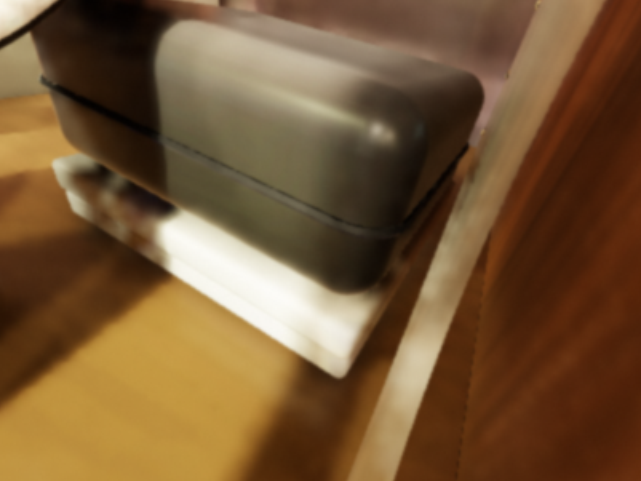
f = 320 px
the dark grey case located at (203, 104) depth estimate - 5.8 cm
the spot at pixel (579, 422) depth estimate - 3.2 cm
the spot at pixel (87, 93) depth estimate - 7.6 cm
the spot at pixel (19, 366) depth estimate - 7.2 cm
the spot at pixel (342, 461) depth estimate - 6.3 cm
